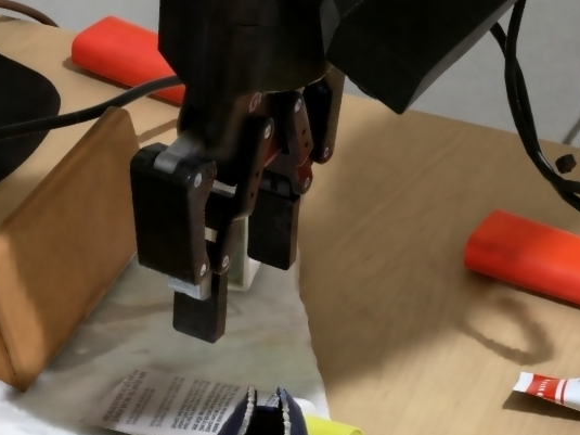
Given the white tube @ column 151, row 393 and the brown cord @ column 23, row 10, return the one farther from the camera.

brown cord

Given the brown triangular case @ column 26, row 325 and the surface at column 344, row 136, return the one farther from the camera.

surface at column 344, row 136

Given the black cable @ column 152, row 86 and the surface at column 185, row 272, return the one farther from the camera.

black cable @ column 152, row 86

